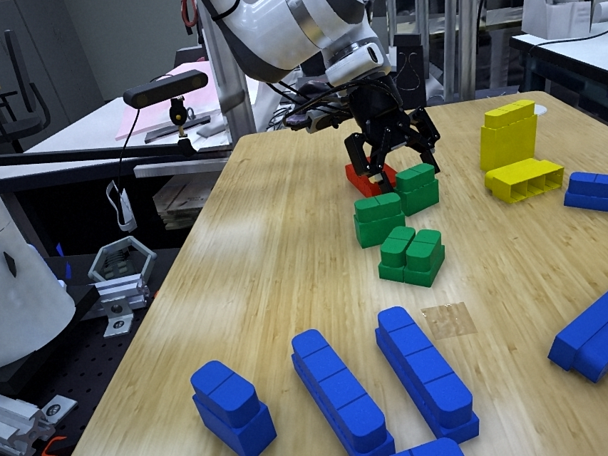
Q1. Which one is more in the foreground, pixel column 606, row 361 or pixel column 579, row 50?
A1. Pixel column 606, row 361

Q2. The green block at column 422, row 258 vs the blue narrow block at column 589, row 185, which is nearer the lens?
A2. The green block

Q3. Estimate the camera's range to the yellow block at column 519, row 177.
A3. 62.0 cm

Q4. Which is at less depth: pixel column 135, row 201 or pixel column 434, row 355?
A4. Pixel column 434, row 355

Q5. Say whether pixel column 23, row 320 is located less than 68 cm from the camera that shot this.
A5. Yep

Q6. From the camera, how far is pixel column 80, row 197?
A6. 163.1 cm

